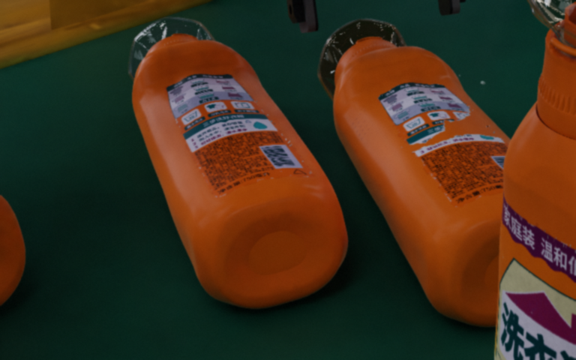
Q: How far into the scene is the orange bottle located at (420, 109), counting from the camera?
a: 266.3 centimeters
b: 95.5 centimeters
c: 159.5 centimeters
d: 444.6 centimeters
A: b: 95.5 centimeters
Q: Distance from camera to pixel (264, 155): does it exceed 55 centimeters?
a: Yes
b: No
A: a: Yes
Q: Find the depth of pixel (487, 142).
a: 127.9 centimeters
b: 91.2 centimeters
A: b: 91.2 centimeters
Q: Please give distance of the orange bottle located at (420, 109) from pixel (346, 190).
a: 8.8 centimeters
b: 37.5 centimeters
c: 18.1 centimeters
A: a: 8.8 centimeters
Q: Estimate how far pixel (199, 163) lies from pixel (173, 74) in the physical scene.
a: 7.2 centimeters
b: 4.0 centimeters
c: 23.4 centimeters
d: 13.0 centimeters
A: d: 13.0 centimeters
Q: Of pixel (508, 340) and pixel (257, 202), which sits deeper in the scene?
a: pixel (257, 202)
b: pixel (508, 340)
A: a: pixel (257, 202)
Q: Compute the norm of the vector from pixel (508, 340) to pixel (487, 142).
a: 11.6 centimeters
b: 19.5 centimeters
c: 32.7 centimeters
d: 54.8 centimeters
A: c: 32.7 centimeters
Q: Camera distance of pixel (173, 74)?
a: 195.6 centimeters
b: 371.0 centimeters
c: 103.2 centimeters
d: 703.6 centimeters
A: c: 103.2 centimeters
